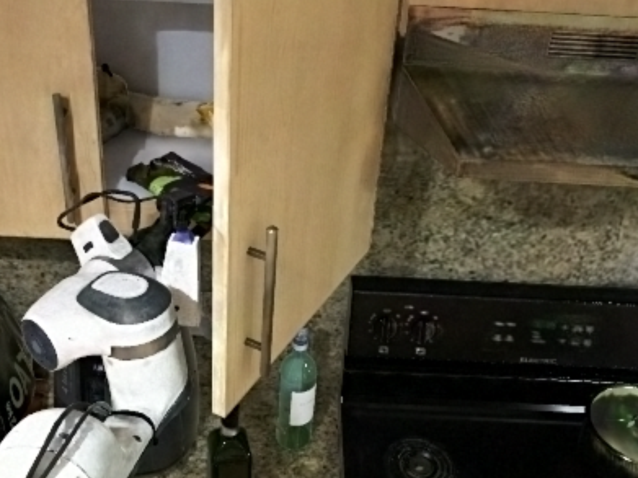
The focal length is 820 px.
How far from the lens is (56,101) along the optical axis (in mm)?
1089

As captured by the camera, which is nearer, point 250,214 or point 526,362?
point 250,214

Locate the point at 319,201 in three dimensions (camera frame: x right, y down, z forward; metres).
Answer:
(0.000, -0.047, 1.030)

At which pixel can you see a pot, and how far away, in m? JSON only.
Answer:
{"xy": [591, 449], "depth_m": 1.614}

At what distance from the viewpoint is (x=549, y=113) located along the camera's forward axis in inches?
41.94

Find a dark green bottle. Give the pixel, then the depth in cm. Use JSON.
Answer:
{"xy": [224, 442], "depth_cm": 139.9}

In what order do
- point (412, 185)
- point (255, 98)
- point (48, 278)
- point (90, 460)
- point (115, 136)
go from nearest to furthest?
point (90, 460)
point (255, 98)
point (115, 136)
point (412, 185)
point (48, 278)

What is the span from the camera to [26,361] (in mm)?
1648

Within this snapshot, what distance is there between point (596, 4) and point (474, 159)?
26.6 cm

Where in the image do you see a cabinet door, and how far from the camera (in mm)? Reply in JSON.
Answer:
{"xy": [328, 13], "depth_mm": 881}

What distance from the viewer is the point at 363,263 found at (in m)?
1.654

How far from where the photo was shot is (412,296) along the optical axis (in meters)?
1.611

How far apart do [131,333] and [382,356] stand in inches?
32.07

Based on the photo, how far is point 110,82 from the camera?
139.3cm

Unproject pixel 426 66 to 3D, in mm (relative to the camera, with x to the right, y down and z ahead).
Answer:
(144, -232, 1097)

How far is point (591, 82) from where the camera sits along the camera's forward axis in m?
1.100

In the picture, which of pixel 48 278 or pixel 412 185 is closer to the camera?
pixel 412 185

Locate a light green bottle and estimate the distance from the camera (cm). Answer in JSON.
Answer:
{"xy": [296, 367], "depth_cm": 159.2}

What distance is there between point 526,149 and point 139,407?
56.3cm

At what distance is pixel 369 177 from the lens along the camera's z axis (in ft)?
3.862

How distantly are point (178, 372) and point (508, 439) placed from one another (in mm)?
947
